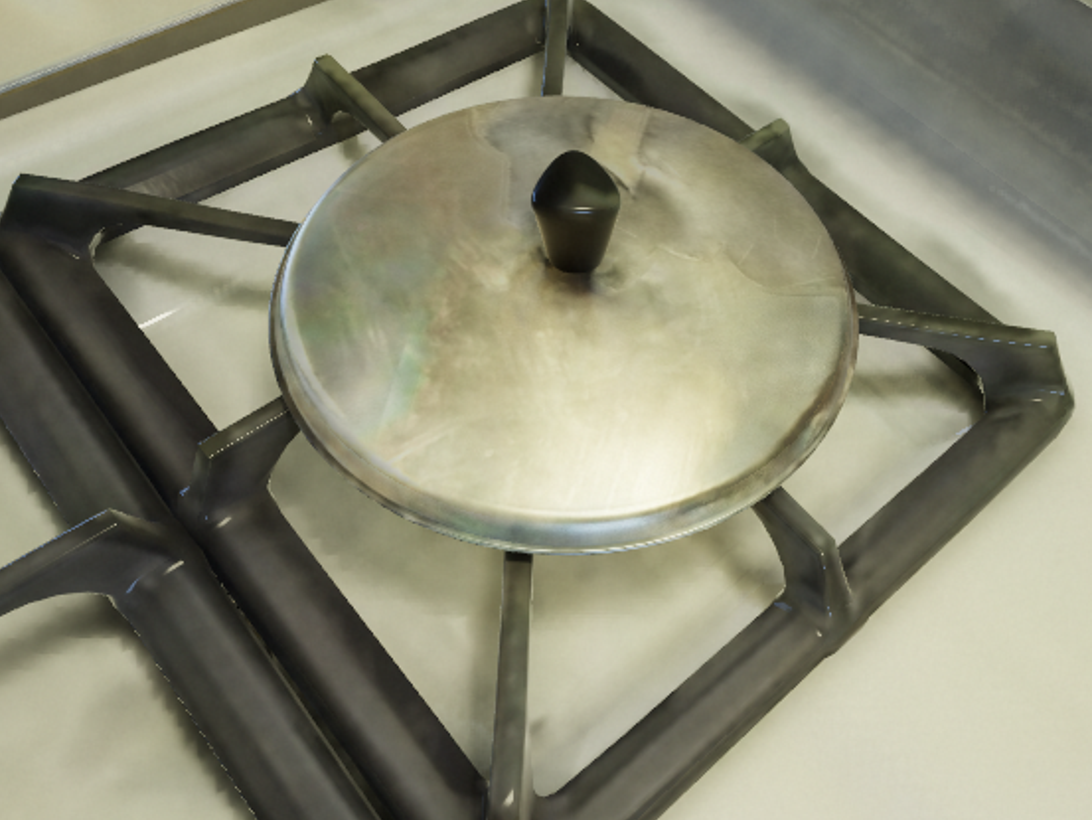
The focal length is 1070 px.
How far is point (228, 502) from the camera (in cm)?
27.4
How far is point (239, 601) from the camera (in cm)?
26.6
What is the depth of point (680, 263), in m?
0.287
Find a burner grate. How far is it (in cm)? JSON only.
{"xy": [277, 732], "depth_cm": 24.4}
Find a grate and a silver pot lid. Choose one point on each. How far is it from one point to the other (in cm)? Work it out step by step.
Grate: at (644, 767), depth ≈ 24.8 cm
Silver pot lid: at (709, 328), depth ≈ 27.7 cm
Difference in the image plane ≈ 10.2 cm
Depth difference = 27.7 - 24.8 = 2.9 cm
Straight-line distance = √(difference in the image plane² + depth difference²) = √(10.2² + 2.9²) = 10.6 cm
